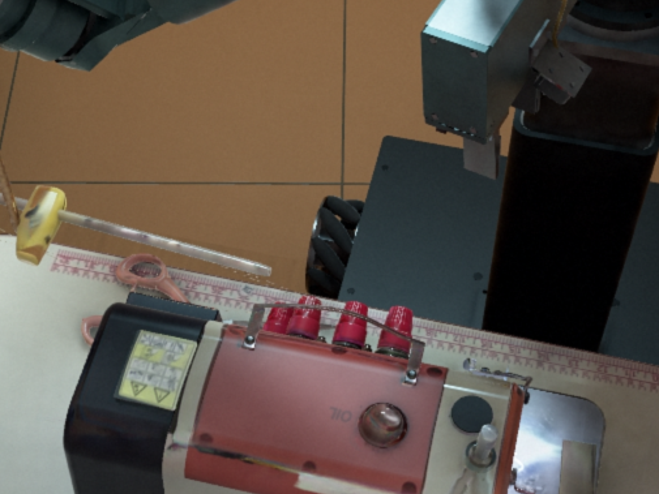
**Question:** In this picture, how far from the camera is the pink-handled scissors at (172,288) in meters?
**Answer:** About 1.22 m.

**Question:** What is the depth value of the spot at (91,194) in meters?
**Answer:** About 2.24 m.

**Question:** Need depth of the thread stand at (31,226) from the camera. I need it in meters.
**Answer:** About 0.73 m.

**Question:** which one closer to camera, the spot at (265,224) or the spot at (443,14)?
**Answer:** The spot at (443,14).

